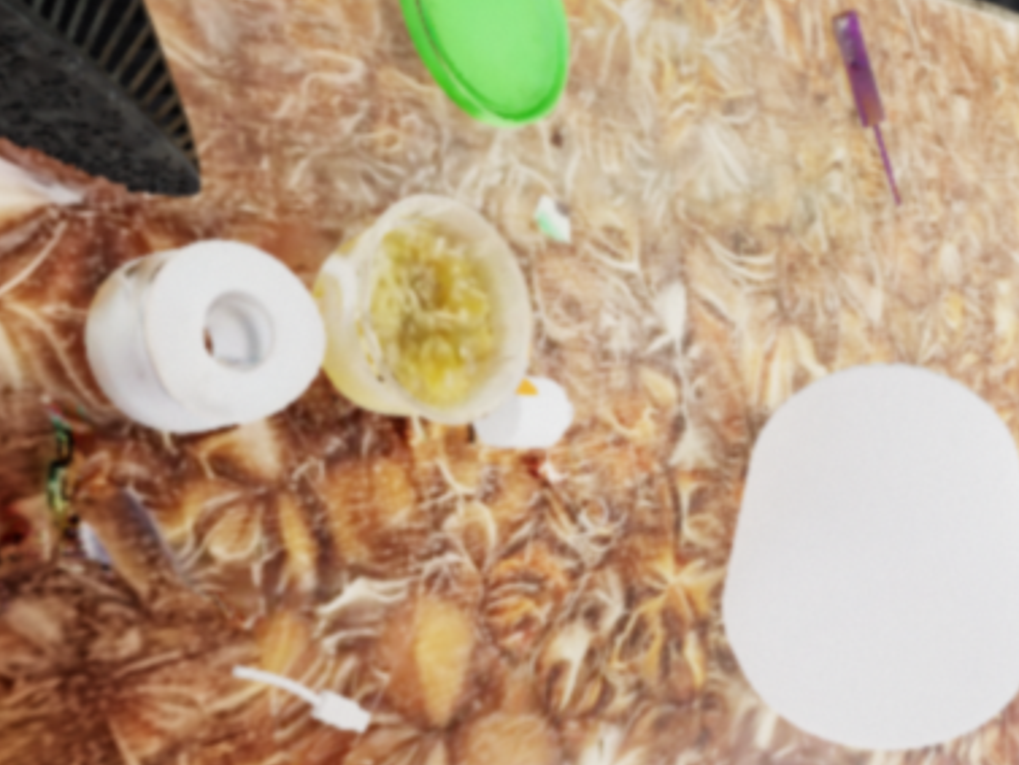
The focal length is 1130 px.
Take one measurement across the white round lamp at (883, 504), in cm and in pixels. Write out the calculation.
True span ≈ 16.4 cm
Opposite edges: (883, 362), (883, 748)
Span in the image = 748 − 362 = 386 px
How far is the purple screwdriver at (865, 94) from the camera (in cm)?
63.2
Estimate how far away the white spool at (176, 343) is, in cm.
29.7
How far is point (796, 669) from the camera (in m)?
0.438
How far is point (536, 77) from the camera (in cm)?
43.3
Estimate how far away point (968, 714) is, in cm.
43.9
